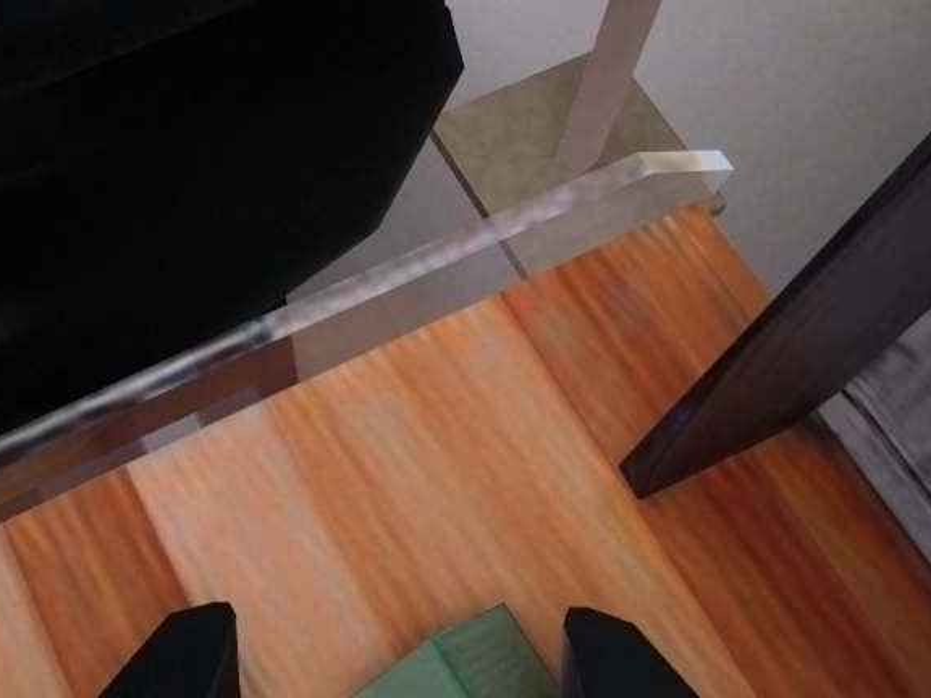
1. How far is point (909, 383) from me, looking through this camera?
about 8.4 inches
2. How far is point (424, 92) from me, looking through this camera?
about 21.2 inches
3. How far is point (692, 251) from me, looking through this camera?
about 10.3 inches
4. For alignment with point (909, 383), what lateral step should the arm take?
3.9 inches to the right
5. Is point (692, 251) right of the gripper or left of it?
right
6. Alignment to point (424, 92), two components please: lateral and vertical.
0.6 inches to the right; 2.3 inches up
